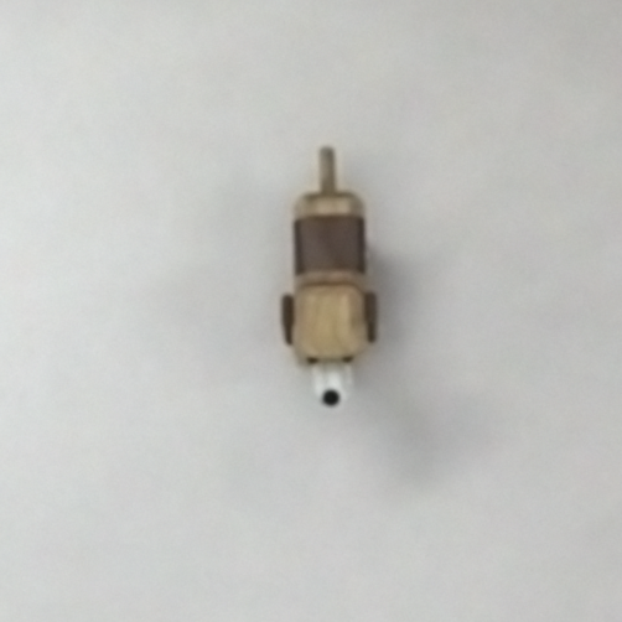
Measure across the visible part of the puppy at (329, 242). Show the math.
Real size ≈ 7.3 cm
Edge pixels: (329, 146), (329, 406)
Size in pixels = 406 - 146 = 260 px
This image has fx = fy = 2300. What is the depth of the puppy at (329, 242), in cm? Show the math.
Distance from the camera = focal length * real size / size in pixels = 2300 * 7.3 / 260 = 64.6 cm
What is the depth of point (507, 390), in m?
0.649
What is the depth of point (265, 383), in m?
0.657
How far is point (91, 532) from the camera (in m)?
0.648
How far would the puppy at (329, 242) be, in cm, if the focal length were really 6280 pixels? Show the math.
Distance from the camera = focal length * real size / size in pixels = 6280 * 7.3 / 260 = 176.3 cm
